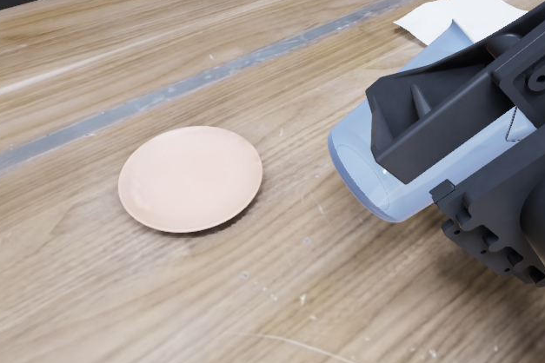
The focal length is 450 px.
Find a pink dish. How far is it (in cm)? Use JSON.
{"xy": [178, 201], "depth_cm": 30.9}
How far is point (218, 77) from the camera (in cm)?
42.4
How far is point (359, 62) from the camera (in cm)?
44.1
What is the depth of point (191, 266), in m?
0.28
